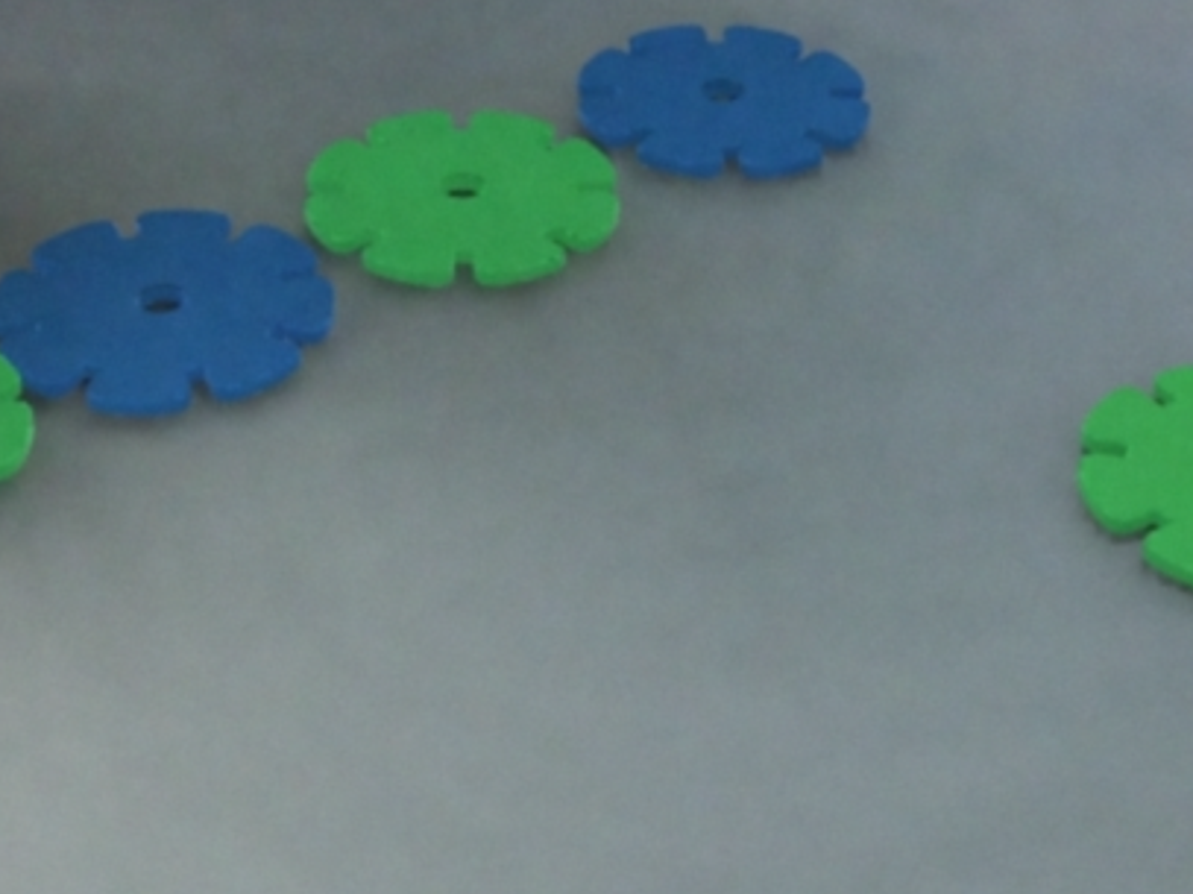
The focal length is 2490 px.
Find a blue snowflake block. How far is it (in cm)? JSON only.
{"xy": [45, 306], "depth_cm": 23.9}
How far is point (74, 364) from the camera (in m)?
0.231
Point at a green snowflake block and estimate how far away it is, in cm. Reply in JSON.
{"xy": [397, 186], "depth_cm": 26.0}
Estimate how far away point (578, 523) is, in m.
0.217
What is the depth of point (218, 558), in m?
0.211
